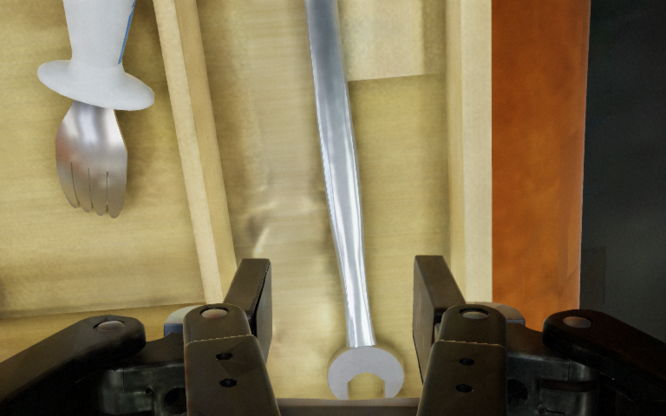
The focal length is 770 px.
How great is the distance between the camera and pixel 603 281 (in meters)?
0.940

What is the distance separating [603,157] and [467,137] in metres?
0.711

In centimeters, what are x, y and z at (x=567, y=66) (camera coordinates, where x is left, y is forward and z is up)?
(-12.5, 41.3, 7.6)

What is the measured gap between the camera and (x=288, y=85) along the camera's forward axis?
0.243 metres

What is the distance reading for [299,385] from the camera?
0.950 ft

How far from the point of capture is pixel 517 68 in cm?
38.9

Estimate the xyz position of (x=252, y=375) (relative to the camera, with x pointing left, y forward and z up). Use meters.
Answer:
(0.011, 0.110, -0.024)

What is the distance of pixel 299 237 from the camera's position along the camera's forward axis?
0.265 meters

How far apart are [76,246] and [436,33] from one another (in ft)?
0.459

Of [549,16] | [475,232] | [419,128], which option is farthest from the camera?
[549,16]

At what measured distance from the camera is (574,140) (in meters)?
0.439

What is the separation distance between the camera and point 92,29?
20.3 cm

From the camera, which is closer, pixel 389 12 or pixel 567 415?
pixel 567 415

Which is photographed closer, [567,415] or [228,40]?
[567,415]

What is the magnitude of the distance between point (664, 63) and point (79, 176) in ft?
2.469

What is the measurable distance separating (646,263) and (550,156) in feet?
1.901

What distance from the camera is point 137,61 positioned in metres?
0.240
